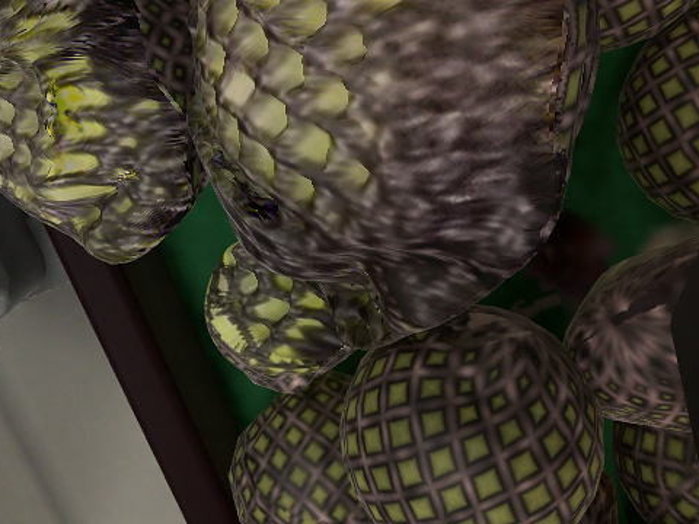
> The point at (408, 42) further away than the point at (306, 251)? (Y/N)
N.
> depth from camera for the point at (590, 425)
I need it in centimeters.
21.0 centimetres.
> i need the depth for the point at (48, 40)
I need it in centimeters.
17.1 centimetres.
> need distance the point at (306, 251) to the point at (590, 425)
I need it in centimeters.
10.0 centimetres.
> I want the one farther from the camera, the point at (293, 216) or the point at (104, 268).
The point at (104, 268).
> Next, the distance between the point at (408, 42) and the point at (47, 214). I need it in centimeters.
10.8 centimetres.
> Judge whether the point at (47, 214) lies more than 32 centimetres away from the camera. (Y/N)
N.
